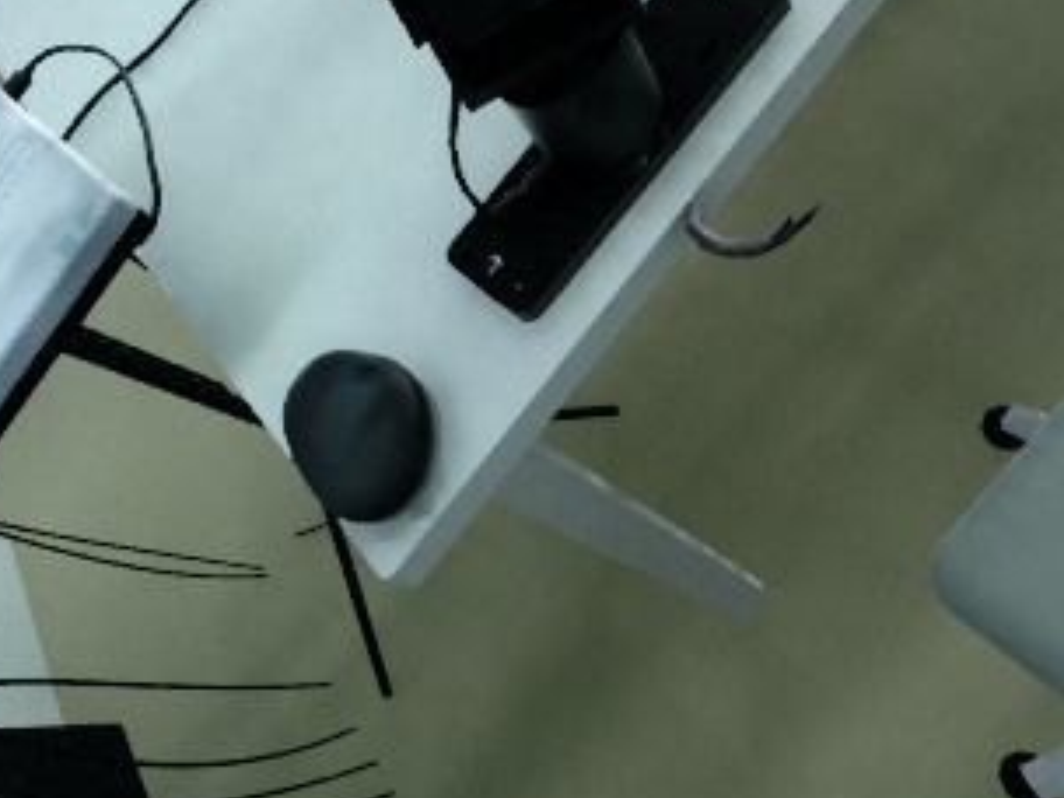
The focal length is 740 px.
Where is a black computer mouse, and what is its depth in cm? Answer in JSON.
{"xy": [383, 428], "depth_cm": 33.7}
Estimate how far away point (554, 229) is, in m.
0.356
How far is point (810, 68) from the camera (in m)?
0.342
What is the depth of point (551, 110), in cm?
30.8
